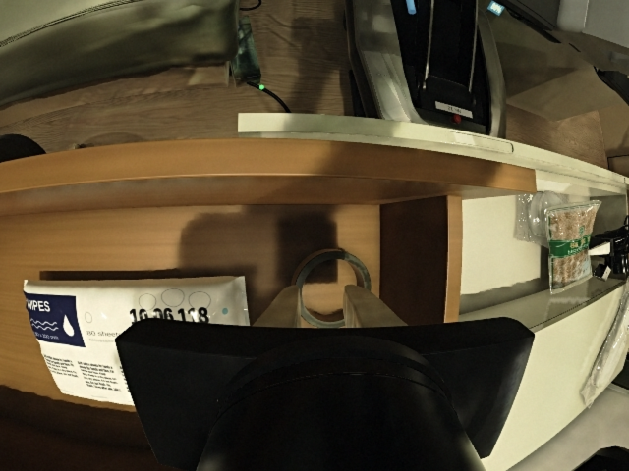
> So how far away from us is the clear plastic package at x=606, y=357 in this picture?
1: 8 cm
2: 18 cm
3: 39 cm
3
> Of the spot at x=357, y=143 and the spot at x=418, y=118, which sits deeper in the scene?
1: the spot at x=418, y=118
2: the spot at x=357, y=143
1
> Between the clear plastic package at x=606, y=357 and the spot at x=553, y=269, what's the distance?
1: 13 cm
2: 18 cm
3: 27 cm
3
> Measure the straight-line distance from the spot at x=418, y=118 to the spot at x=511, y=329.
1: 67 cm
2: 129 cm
1
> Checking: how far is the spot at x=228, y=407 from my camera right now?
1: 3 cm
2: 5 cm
2
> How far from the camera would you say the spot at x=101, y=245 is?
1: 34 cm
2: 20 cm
2
